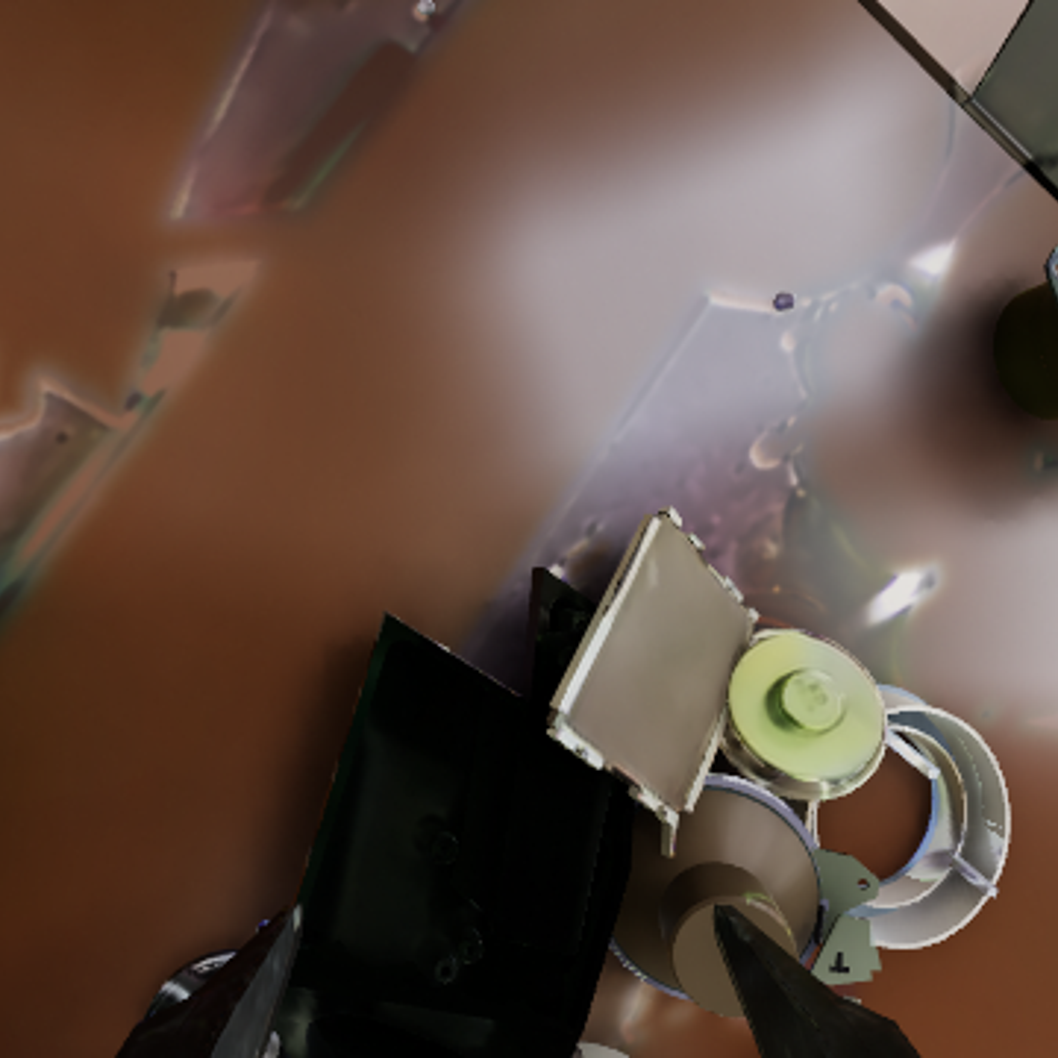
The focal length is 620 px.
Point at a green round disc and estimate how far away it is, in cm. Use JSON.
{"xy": [797, 695], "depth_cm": 18.7}
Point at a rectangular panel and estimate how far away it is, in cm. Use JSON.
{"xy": [665, 692], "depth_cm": 18.0}
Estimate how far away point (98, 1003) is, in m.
0.170
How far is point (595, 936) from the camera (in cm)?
17.7
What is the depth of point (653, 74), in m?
0.212
